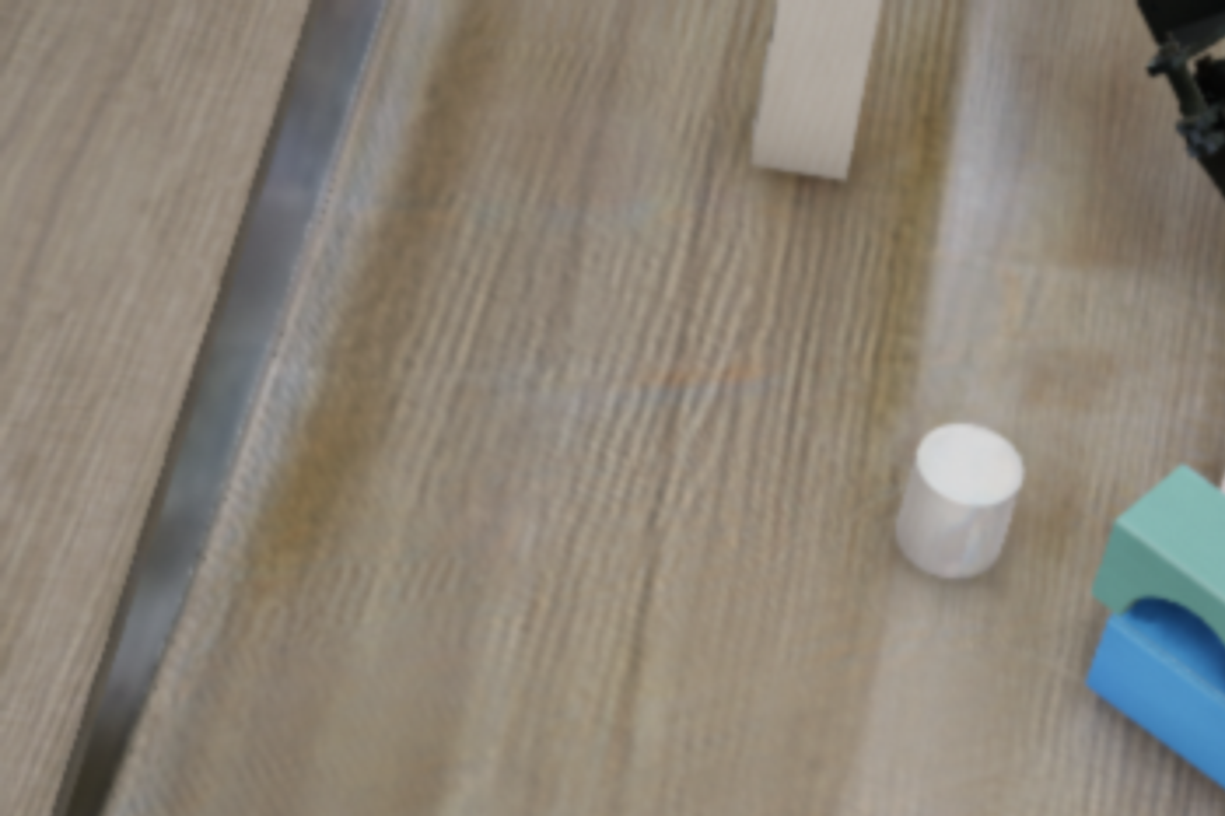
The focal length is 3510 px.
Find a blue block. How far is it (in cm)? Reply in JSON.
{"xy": [1156, 684], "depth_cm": 89.4}
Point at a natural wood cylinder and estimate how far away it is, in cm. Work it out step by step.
Position in the image: (974, 474)
Endpoints: (937, 573), (981, 427)
Apparent size = sqrt((981 - 937)^2 + (573 - 427)^2) = 152 px
Real size ≈ 4.0 cm
Depth = focal length * real size / apparent size = 3510 * 4.0 / 152 = 92.4 cm
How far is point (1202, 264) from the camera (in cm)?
103.0
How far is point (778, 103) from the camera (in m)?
1.007
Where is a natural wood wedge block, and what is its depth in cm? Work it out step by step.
Position in the image: (838, 40)
Endpoints: (763, 73), (864, 92)
Apparent size = sqrt((864 - 763)^2 + (92 - 73)^2) = 103 px
Real size ≈ 2.9 cm
Depth = focal length * real size / apparent size = 3510 * 2.9 / 103 = 98.8 cm
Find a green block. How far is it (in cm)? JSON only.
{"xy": [1184, 541], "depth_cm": 87.2}
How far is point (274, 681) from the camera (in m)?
0.867
